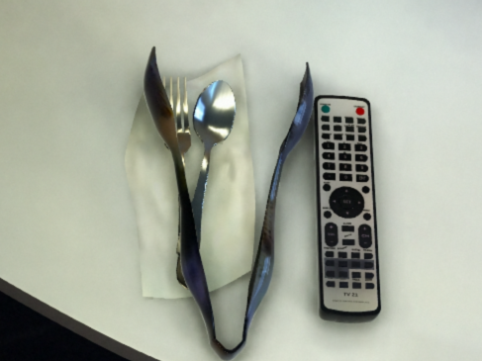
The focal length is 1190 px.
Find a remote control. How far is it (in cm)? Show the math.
Position in the image: (351, 135)
Endpoints: (315, 209), (375, 208)
Span in pixels = sqrt((375 - 315)^2 + (209 - 208)^2) = 60 px
Actual span: about 5.0 cm
Depth = focal length * actual span / span in pixels = 1190 * 5.0 / 60 = 99.2 cm
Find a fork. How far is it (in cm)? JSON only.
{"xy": [184, 135], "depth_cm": 100.2}
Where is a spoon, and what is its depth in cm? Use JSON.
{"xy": [217, 110], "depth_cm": 101.5}
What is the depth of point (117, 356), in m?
1.698
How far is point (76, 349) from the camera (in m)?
1.694
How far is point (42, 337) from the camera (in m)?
1.695
